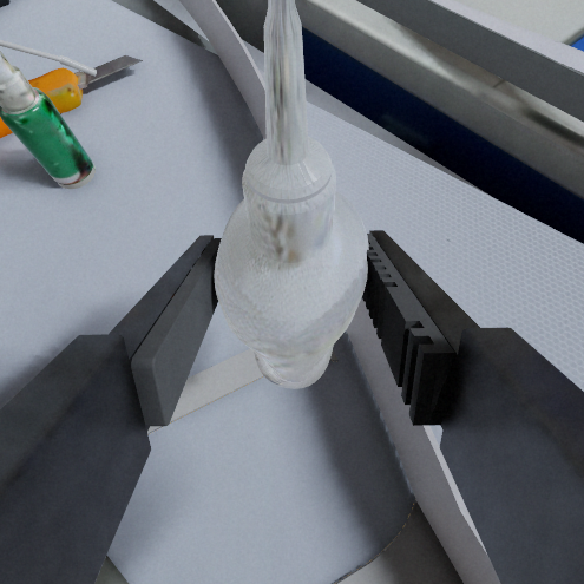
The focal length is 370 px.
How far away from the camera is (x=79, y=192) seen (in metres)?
0.262

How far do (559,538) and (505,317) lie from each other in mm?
217

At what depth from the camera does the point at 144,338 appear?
0.051 meters

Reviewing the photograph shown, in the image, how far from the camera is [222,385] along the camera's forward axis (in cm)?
19.9

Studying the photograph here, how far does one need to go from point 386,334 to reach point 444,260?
0.629ft

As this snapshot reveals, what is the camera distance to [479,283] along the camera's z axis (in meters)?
0.229

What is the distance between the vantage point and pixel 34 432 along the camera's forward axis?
3.0 cm

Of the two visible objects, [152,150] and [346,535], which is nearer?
[346,535]

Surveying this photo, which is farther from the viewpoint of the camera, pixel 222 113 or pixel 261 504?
pixel 222 113

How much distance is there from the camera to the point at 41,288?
227 mm

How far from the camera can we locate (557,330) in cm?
21.6

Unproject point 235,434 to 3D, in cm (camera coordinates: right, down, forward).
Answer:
(-3.0, 7.4, 19.0)

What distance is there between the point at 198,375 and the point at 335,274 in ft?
0.491

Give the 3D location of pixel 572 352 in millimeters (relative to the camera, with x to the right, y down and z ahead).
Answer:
(156, 33, 210)

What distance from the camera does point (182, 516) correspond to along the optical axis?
174 millimetres

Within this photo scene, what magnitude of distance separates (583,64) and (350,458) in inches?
15.55

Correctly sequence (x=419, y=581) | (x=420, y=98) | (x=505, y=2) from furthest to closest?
(x=505, y=2)
(x=420, y=98)
(x=419, y=581)
